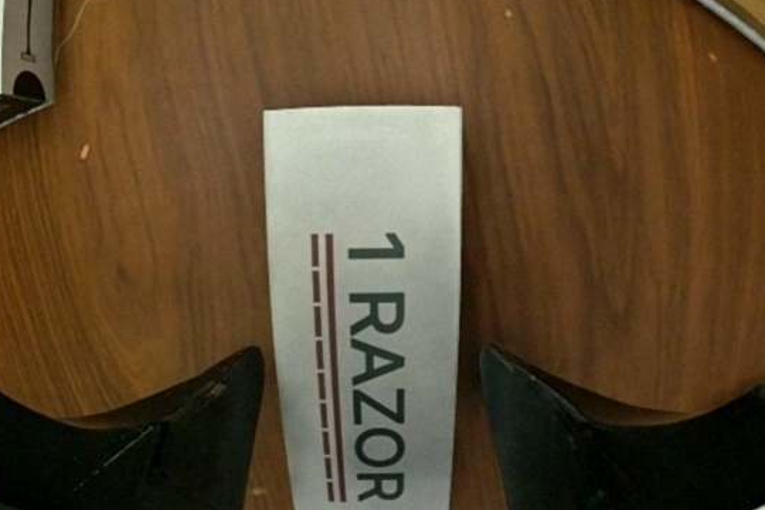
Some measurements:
Measure the gap from the fingertips to the point at <735, 210>.
Roughly 172 millimetres.
